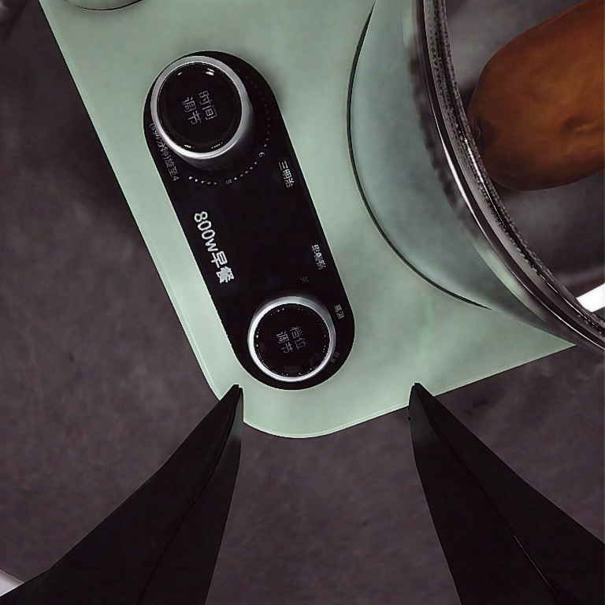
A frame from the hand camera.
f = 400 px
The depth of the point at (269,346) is 146 mm.
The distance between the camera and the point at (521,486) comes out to 78 mm.
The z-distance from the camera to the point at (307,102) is 149 mm.
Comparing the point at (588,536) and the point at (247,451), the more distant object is the point at (247,451).
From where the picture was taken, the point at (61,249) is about 212 mm away.
